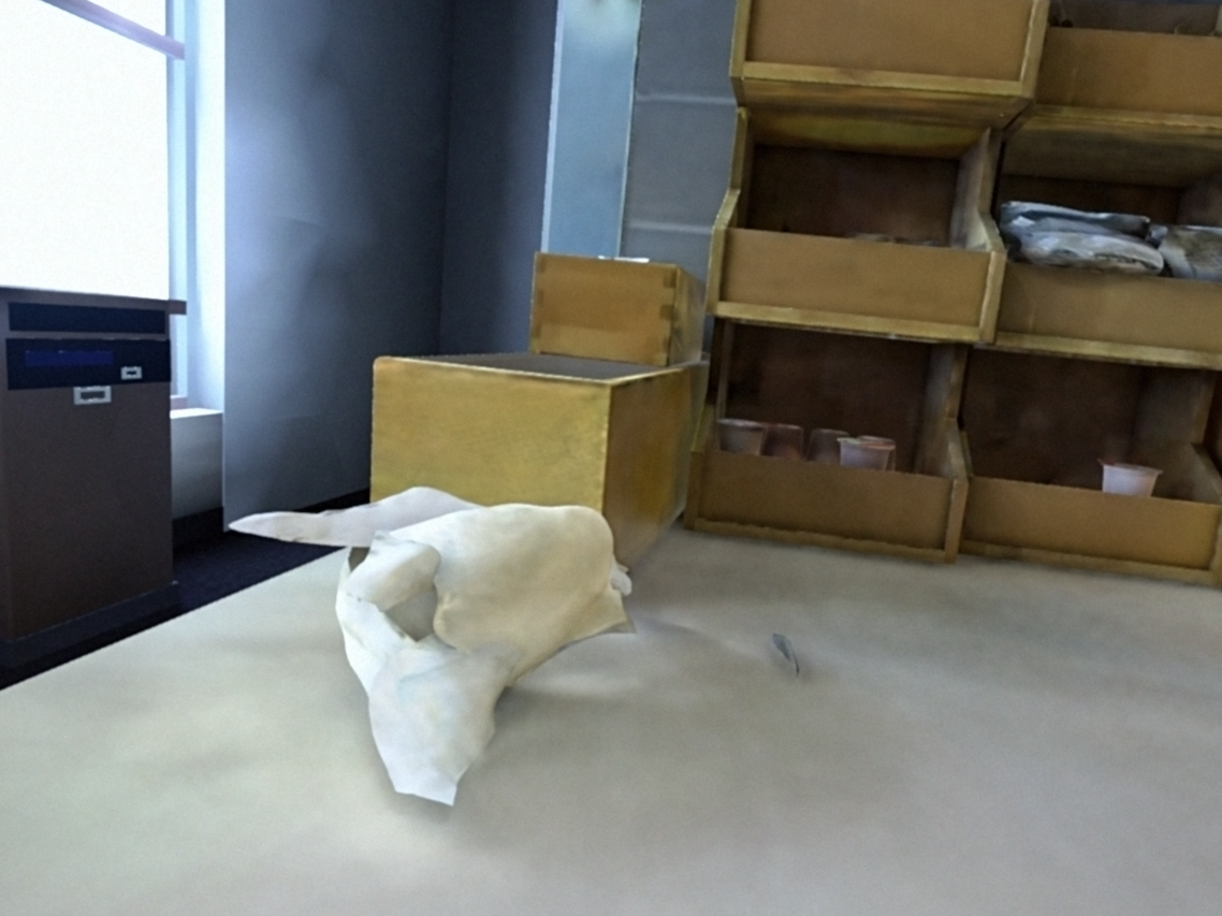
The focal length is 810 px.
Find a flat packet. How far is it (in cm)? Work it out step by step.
Position in the image: (1130, 249)
Edge pixels: (1022, 244), (1161, 257)
Apparent span = √((1161 − 1022)² + (257 − 244)²) = 140 px
True span ≈ 7.9 cm
Depth = focal length × true span / apparent span = 810 × 7.9 / 140 = 45.7 cm
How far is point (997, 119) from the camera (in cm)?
47.8
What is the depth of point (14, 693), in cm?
23.2
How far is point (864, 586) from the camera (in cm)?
42.3
